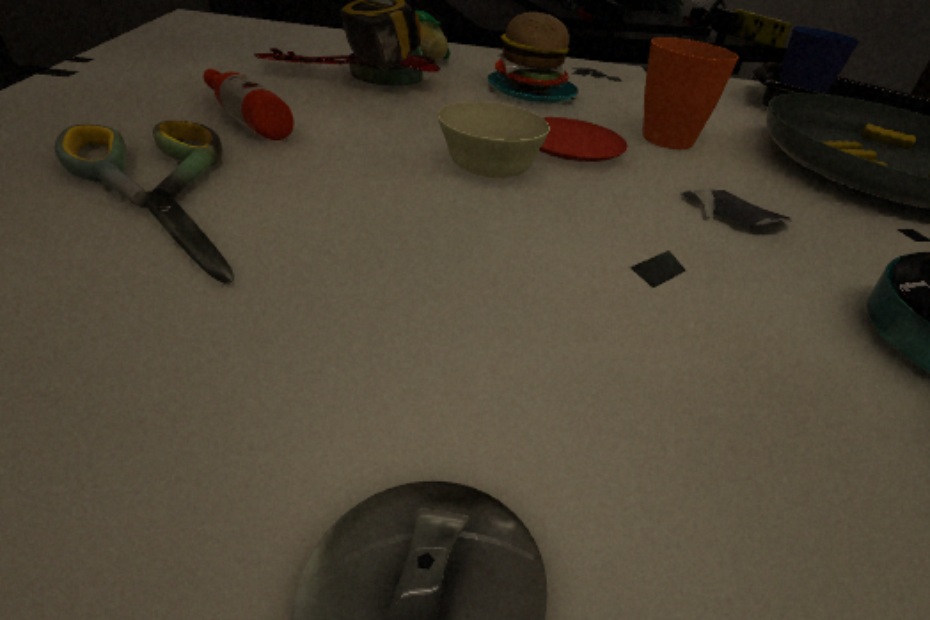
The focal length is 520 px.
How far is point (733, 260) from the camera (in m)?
0.349
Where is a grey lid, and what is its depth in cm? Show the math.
Location: (435, 601)
Opposite edges: (292, 607), (546, 607)
Span in pixels = 546 - 292 = 254 px
Physical span: about 7.3 cm
Depth = focal length * physical span / span in pixels = 520 * 7.3 / 254 = 14.9 cm
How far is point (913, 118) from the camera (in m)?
0.582
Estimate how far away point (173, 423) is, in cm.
19.6
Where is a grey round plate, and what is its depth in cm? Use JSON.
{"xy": [804, 143], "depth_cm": 46.0}
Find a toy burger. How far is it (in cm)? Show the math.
Location: (535, 34)
Opposite edges: (511, 19), (567, 43)
Span in pixels = sqrt((567 - 511)^2 + (43 - 19)^2) = 61 px
Physical span: about 6.1 cm
Depth = focal length * physical span / span in pixels = 520 * 6.1 / 61 = 52.0 cm
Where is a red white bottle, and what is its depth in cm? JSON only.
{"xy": [258, 118], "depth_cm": 37.9}
